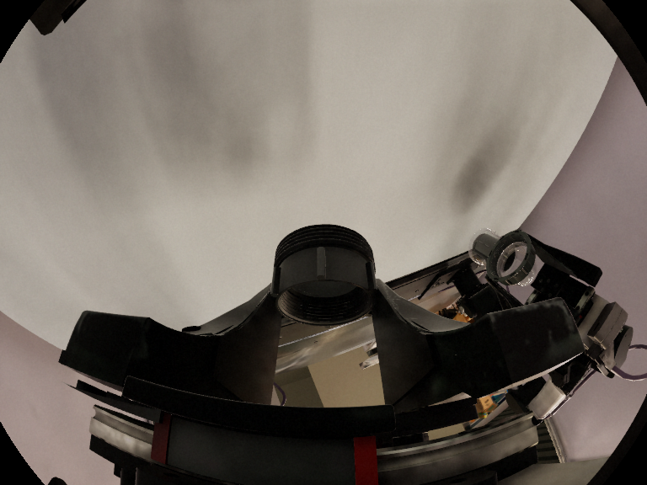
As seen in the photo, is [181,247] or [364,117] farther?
[181,247]

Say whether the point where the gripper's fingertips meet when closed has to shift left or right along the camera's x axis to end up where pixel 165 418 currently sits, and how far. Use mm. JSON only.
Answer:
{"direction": "left", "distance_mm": 23}

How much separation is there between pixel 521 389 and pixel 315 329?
50.2 cm

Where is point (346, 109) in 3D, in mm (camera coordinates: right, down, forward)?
(17, -95, 165)

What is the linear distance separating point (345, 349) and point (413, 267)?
1.725ft

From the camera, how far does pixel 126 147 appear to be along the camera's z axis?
0.395 ft

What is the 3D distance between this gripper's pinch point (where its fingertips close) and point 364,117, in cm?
12.3

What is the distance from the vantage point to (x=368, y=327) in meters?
0.691

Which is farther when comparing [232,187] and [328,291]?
[232,187]

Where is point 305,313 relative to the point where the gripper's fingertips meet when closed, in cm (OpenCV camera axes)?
(-1.1, 2.2, 0.3)

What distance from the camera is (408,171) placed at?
0.790 feet

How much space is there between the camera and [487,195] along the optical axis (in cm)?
35.2

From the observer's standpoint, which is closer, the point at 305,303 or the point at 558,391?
the point at 305,303

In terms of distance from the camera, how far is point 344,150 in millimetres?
194

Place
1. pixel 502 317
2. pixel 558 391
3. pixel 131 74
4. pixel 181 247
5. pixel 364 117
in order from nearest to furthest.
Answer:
pixel 502 317, pixel 131 74, pixel 364 117, pixel 181 247, pixel 558 391

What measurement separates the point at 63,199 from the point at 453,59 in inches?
12.67

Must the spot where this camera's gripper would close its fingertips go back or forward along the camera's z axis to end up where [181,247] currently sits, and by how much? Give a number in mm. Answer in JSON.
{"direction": "forward", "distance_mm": 63}

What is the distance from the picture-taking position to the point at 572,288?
0.660 ft

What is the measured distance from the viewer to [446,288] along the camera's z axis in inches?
26.53

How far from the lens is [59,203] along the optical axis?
0.378 feet

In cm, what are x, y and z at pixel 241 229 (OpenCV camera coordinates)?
(-7.3, -1.2, 21.9)

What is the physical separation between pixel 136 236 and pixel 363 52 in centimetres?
22.2

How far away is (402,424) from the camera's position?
0.061 meters

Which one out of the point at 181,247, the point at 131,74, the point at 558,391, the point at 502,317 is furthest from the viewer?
the point at 558,391

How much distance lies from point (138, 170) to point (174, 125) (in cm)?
4.2

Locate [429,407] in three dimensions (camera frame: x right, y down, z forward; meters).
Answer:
(0.033, 0.052, 0.063)

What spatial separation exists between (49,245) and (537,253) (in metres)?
0.528
